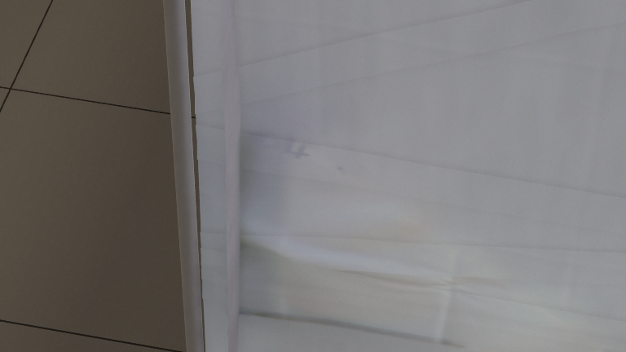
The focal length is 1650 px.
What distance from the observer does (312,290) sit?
213.9 centimetres

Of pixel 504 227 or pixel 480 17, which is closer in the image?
pixel 480 17

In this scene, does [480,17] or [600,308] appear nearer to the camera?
[480,17]

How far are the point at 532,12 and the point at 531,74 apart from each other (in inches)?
3.49

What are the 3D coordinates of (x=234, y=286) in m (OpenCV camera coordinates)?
(-0.101, 0.142, 2.122)

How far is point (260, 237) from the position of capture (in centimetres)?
208.8

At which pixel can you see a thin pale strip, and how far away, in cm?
[234,310], 215.8 cm

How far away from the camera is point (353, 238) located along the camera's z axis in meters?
2.060

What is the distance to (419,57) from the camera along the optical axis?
1815mm

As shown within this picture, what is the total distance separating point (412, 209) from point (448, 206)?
0.154ft

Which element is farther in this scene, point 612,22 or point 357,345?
point 357,345

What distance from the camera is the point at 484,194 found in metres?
1.949

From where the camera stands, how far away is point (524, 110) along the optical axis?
6.034 ft

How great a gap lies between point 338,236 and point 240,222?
0.126 meters

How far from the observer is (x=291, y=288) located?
2.143 m

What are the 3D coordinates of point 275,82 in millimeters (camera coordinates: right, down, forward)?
(-43, -107, 1892)

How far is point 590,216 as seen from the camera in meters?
1.936

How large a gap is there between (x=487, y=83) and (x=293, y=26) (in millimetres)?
223
